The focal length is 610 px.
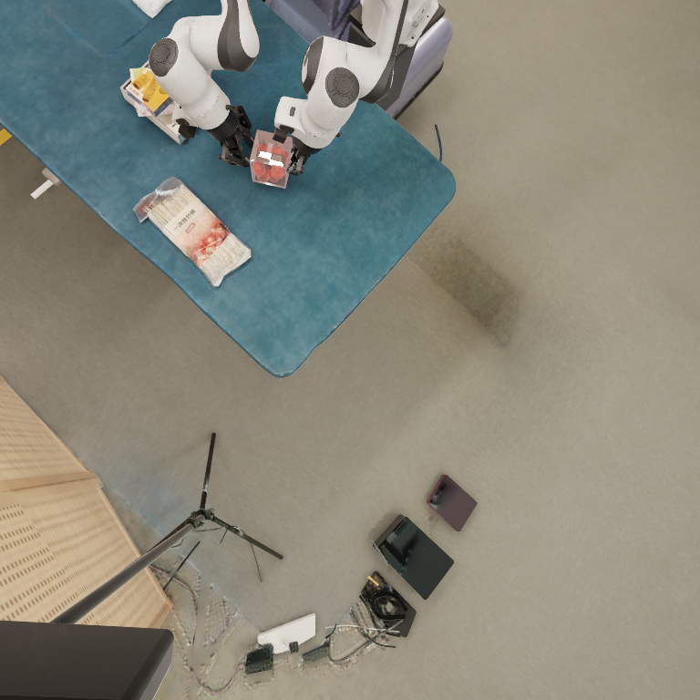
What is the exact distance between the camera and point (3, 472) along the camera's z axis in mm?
1454

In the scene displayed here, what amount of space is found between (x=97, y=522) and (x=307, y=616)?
0.763m

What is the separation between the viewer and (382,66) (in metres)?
1.198

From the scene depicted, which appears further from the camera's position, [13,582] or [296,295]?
[296,295]

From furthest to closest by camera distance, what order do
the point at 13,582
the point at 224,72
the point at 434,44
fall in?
the point at 434,44 > the point at 224,72 > the point at 13,582

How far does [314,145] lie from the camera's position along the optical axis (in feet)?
4.184

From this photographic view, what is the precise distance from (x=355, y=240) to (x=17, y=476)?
1025 millimetres

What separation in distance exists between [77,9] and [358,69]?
85.9 centimetres

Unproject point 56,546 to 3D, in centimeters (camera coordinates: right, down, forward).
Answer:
(-70.5, 47.1, 145.8)

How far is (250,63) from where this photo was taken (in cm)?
119.3

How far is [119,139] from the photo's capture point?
150.6cm

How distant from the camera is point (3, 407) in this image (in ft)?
6.066

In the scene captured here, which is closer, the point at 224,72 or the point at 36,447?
the point at 224,72

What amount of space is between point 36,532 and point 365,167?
1186 mm

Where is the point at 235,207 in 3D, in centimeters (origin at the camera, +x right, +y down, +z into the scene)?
(-28.4, -35.5, 151.1)

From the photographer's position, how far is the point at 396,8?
1110 millimetres

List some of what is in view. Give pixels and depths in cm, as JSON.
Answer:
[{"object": "small black block", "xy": [259, 659], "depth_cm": 200.6}, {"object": "dark maroon box", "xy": [458, 499], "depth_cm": 215.9}, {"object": "black case", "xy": [404, 556], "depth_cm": 205.2}, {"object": "light stand", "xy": [71, 648], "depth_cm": 52.0}]

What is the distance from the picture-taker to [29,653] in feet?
1.646
